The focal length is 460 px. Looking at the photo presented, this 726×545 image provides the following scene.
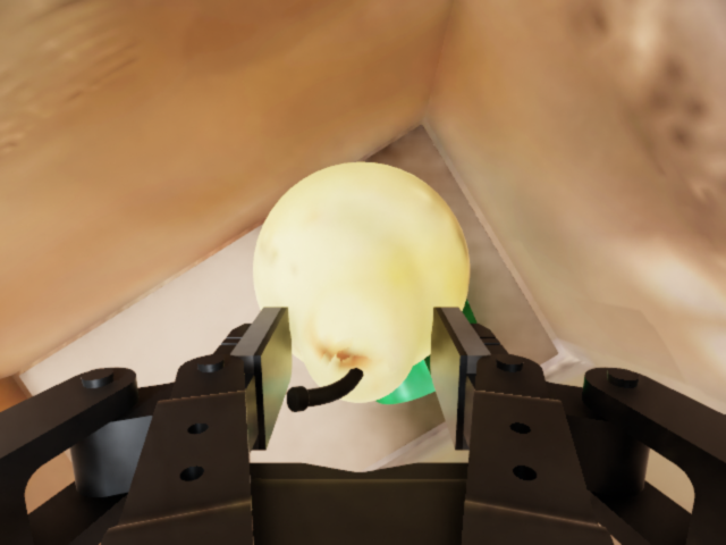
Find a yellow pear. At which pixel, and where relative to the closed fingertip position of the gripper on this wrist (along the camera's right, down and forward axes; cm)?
(331,235), offset (-0.8, -3.1, -0.2)

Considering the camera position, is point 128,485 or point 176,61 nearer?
point 128,485

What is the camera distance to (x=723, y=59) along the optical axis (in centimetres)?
7.5

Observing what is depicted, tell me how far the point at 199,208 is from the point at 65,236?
0.053 m

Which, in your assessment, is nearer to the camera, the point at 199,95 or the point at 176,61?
the point at 176,61

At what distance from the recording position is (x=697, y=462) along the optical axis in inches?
2.49

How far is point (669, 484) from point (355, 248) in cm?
12.4

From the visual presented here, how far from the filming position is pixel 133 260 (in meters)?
0.205

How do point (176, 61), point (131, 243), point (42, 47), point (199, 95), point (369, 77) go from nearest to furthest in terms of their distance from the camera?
point (42, 47) < point (176, 61) < point (199, 95) < point (369, 77) < point (131, 243)

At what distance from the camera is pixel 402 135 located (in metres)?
0.253

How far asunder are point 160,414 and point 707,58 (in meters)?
0.102

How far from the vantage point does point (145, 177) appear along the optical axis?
14.8 cm

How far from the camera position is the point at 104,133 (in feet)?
0.373

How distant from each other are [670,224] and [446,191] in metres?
0.143

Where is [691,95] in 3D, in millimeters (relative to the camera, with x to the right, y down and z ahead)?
(60, -32, 85)

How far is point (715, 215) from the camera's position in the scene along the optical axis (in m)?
0.099

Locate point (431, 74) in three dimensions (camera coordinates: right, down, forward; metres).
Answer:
(0.029, -0.085, 0.198)

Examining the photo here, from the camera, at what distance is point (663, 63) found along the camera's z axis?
8.7 centimetres
